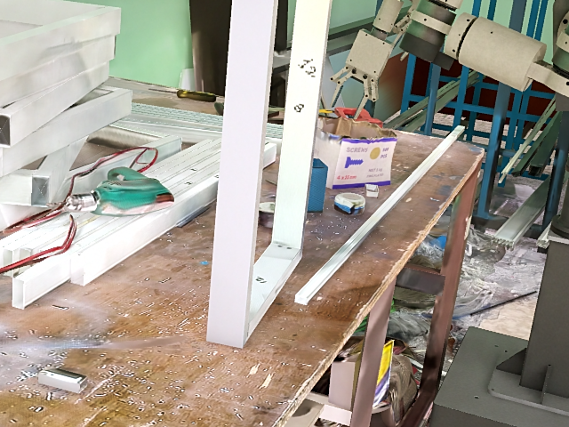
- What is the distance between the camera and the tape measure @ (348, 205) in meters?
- Roughly 1.79 m
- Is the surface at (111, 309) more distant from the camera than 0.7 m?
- Yes
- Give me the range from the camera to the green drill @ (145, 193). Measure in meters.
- Roughly 1.54 m
